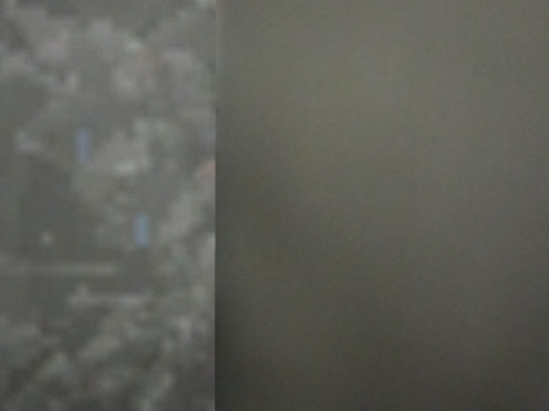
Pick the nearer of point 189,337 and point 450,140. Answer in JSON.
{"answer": "point 450,140"}
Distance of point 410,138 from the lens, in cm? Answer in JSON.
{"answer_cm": 114.7}
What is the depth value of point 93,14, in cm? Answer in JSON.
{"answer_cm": 108.0}
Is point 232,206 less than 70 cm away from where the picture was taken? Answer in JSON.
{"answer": false}
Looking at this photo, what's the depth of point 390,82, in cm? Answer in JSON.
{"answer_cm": 114.7}
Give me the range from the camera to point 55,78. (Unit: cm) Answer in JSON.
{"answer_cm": 104.4}
